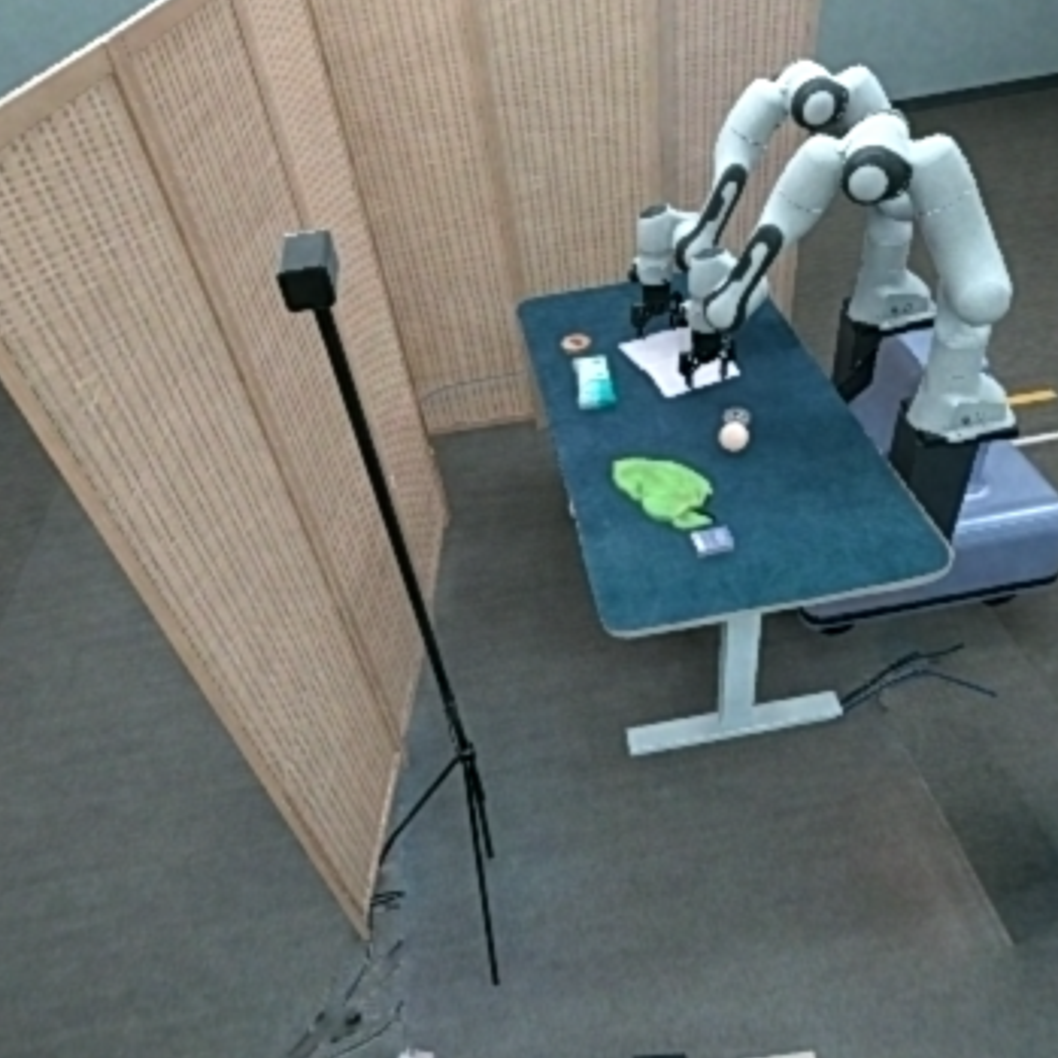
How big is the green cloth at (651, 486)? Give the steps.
Physical span ≈ 22.8 cm
Opposite edges: (612, 471), (704, 506)
Span in the image = √((704 - 612)² + (506 - 471)²) = 98 px
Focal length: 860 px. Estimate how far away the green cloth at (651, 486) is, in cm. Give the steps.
Distance = focal length × physical span / span in the image = 860 × 22.8 / 98 = 200.1 cm
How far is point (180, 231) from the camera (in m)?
1.296
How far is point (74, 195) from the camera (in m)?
1.068
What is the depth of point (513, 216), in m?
2.796
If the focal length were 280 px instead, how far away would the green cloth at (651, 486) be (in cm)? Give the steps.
Distance = focal length × physical span / span in the image = 280 × 22.8 / 98 = 65.1 cm
